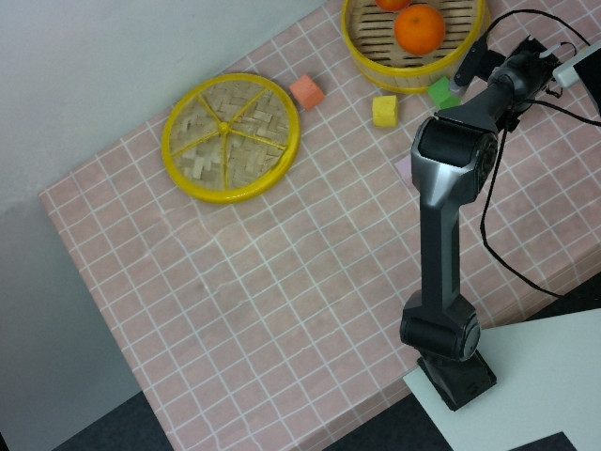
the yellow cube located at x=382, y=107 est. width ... 0.04 m
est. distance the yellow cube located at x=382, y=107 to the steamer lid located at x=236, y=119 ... 0.23 m
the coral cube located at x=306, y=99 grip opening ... 0.05 m
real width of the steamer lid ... 0.22 m
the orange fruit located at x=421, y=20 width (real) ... 0.08 m
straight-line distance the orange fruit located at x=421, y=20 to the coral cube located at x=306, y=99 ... 0.21 m
